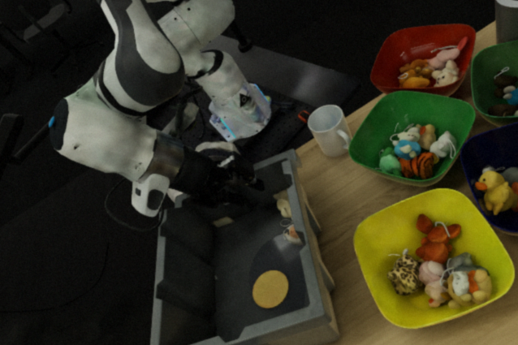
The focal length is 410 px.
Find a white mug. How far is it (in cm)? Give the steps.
Location: (330, 120)
Endpoints: (319, 107), (342, 154)
Size in the image = √((342 - 319)² + (154 - 107)²) = 52 px
Physical size ≈ 11.2 cm
Distance from the camera = focal length · physical size / size in the image = 410 · 11.2 / 52 = 88.3 cm
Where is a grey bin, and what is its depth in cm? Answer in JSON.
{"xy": [194, 312], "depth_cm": 73.7}
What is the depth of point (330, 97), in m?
1.203
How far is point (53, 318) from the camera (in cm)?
221.3
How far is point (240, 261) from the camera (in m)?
0.827
